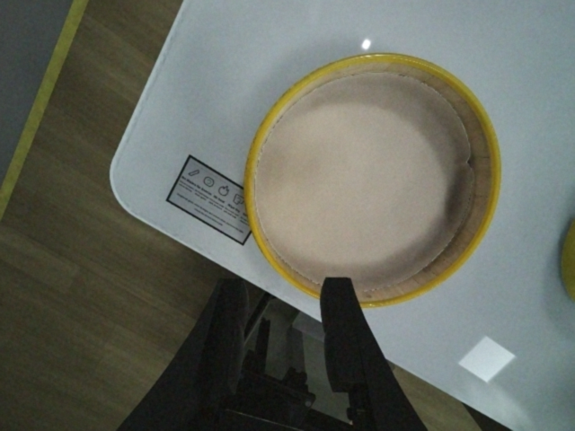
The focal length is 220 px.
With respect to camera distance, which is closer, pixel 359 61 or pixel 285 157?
pixel 359 61

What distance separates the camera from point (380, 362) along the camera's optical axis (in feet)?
0.275

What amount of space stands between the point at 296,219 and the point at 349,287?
0.126 meters

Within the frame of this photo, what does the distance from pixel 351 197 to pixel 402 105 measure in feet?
0.310

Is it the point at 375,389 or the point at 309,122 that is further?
the point at 309,122

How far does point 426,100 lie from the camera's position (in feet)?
0.644

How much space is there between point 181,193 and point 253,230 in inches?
4.52

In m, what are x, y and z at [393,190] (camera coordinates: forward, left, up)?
(0.221, -0.105, 0.025)

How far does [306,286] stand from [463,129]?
0.195 metres

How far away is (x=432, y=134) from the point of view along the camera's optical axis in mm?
209

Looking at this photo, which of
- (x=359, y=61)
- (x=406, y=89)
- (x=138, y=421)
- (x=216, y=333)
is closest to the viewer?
(x=138, y=421)

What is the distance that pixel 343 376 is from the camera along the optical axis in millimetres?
82

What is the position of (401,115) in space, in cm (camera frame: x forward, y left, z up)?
(20.6, -10.5, 9.3)

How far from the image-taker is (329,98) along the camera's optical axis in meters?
0.203

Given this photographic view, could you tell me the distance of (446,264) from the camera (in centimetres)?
20.5

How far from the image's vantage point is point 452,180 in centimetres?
21.7

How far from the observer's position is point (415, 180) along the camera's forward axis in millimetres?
219

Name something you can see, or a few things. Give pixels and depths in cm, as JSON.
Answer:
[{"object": "bamboo steamer basket", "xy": [483, 154], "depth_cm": 18.6}]
